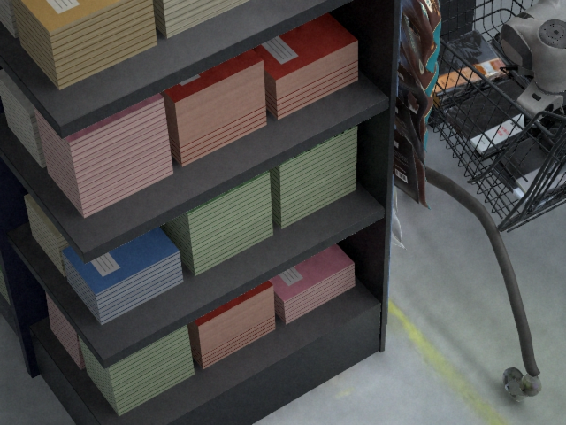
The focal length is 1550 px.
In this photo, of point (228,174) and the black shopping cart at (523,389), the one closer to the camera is point (228,174).
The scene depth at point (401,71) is 2.97 meters.
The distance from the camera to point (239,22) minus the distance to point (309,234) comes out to -0.52 meters.
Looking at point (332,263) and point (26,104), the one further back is point (332,263).
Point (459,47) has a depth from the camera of 3.54 meters.
